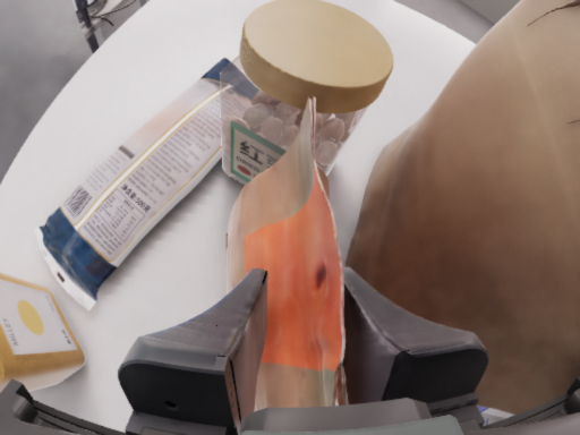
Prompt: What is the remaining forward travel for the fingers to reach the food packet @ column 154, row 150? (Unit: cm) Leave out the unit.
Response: 15.2

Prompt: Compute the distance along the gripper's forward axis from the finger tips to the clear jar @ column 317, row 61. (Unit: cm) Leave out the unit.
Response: 5.9

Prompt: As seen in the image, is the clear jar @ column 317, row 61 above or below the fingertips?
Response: above

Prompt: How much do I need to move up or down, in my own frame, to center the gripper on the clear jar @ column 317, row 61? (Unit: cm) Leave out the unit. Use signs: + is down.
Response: -9.7

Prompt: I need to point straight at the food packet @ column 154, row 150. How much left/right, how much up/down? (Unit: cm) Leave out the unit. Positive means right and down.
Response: [-12.8, -4.2]

